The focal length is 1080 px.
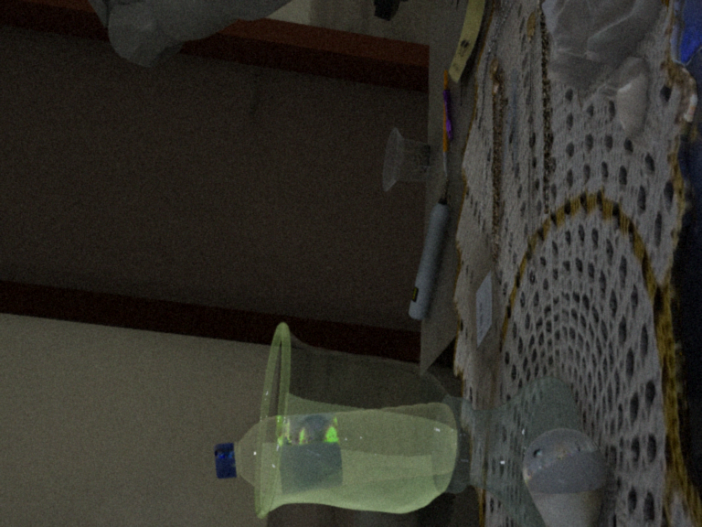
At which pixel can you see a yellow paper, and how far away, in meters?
(471, 26), 1.491 meters

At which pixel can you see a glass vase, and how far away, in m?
(374, 416), 0.881 m

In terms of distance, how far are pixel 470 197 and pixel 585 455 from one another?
59.8cm

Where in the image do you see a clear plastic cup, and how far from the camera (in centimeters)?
(400, 159), 162.5 centimeters

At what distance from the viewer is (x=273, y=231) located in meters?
2.66

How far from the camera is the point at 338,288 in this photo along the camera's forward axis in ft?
8.62

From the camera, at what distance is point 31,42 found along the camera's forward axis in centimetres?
273.7

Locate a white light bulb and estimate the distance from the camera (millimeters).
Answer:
(563,473), 816 millimeters

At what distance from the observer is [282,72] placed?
9.343 feet

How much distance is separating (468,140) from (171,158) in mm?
1401

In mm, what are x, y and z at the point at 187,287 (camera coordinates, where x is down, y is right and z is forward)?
(57, -386, 2553)

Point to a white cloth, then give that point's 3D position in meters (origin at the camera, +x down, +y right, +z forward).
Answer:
(601, 37), at (-0.191, 0.213, 0.915)

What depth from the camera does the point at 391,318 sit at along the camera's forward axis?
8.607ft

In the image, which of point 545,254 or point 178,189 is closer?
point 545,254

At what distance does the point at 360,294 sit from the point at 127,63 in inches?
33.38

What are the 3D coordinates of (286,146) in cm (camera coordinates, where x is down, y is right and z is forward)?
(-29.8, -16.5, 276.0)

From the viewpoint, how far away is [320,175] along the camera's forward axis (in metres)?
2.75

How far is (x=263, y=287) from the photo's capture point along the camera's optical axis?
8.500 ft

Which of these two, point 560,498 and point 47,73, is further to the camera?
point 47,73

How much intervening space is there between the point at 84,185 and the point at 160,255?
257mm

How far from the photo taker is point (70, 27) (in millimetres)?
2737

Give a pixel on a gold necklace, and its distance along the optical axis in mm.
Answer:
(494, 62), 1313 mm

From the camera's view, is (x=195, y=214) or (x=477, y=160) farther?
(x=195, y=214)
